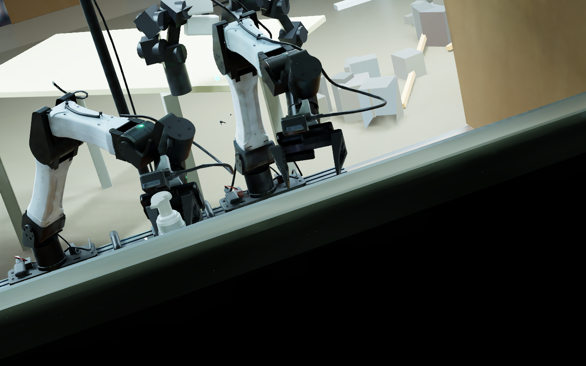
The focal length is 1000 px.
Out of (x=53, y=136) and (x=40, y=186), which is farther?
(x=40, y=186)

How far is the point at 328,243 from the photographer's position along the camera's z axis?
4.428 ft

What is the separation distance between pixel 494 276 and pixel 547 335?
149mm

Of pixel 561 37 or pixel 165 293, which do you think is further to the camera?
pixel 561 37

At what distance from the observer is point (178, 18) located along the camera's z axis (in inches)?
123.34

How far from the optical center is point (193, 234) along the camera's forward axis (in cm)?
143.2

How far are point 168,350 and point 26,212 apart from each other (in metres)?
0.916

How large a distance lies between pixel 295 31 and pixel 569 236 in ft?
6.370

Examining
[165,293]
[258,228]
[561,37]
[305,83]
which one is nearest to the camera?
[165,293]

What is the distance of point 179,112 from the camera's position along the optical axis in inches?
132.52

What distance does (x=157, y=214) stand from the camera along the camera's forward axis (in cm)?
171.2

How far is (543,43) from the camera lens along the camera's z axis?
195.2 centimetres

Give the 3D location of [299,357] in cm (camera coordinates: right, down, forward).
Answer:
(0.9, 24.5, 140.0)

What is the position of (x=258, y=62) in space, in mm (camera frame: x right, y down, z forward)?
(-64, -226, 1888)

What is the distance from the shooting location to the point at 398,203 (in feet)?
4.615

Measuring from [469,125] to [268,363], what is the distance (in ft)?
4.090

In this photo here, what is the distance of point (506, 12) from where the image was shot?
205.9 centimetres

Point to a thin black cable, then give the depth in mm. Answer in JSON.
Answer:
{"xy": [115, 51], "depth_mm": 2148}
